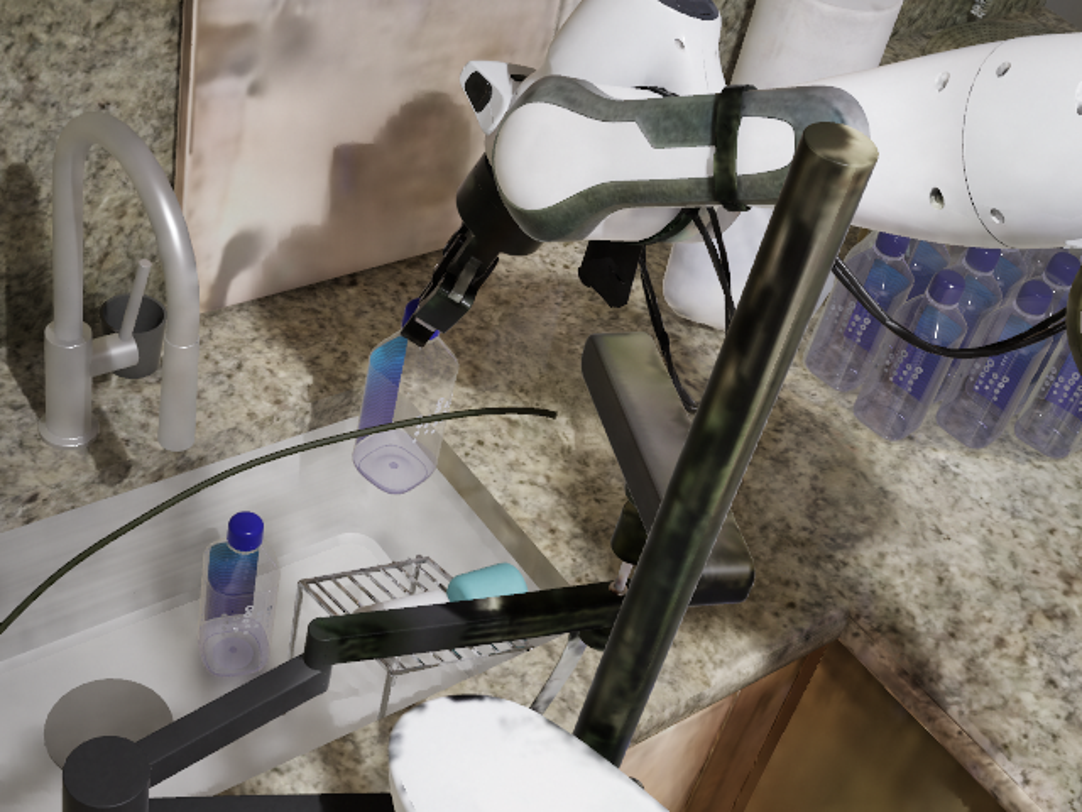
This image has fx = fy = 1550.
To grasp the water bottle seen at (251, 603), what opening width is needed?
0.07 m
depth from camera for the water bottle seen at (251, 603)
1.35 m
